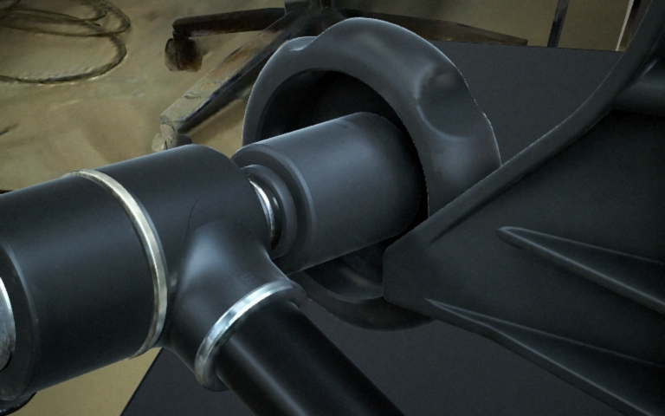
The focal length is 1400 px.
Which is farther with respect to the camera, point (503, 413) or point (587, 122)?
point (503, 413)

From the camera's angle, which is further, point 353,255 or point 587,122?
point 353,255

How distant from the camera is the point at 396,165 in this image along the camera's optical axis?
0.31 m

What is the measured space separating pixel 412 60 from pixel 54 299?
0.317ft

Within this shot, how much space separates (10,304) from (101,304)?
0.63 inches

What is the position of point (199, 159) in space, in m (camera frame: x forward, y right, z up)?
(0.277, -0.026, 0.010)

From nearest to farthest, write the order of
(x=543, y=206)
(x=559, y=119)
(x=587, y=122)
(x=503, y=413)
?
1. (x=587, y=122)
2. (x=543, y=206)
3. (x=503, y=413)
4. (x=559, y=119)

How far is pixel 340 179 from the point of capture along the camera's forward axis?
0.30m

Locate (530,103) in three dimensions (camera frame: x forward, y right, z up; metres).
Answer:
(0.776, 0.110, 0.058)

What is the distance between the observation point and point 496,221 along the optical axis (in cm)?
28.1

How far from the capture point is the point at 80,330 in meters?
0.25

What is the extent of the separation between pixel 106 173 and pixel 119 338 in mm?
32

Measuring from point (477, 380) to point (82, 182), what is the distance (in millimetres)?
345

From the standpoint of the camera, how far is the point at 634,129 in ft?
0.84

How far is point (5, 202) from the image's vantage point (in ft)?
0.82

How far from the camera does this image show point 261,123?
0.33 m

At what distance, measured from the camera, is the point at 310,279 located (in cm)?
33.0

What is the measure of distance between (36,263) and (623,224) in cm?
10.9

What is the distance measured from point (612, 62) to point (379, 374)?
0.31 meters

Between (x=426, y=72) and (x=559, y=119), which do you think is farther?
(x=559, y=119)

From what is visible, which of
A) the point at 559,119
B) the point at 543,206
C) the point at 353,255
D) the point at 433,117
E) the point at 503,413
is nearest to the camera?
the point at 543,206

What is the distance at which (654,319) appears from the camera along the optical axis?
0.27 m

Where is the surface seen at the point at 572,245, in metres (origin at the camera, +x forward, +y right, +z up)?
(0.272, 0.047, -0.007)
